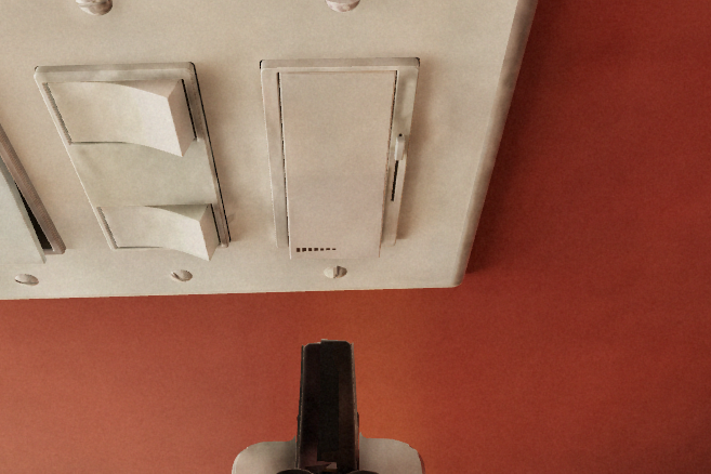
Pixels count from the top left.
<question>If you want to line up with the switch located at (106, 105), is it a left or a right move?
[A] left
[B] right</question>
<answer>[A]</answer>
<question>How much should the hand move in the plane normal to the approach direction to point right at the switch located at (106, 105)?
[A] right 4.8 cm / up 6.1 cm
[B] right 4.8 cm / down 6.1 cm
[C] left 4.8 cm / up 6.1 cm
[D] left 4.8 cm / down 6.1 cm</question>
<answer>[C]</answer>
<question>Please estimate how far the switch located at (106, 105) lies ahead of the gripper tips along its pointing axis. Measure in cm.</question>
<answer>1.4 cm</answer>
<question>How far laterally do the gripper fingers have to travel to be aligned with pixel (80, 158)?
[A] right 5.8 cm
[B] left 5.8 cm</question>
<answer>[B]</answer>
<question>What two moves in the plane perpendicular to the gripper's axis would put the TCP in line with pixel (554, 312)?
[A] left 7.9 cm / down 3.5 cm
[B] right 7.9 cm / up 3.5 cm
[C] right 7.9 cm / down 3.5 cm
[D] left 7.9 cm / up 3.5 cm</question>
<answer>[C]</answer>
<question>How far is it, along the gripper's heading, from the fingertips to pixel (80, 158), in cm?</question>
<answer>2.0 cm</answer>
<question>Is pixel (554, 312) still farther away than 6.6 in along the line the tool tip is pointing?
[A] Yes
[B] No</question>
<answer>[B]</answer>
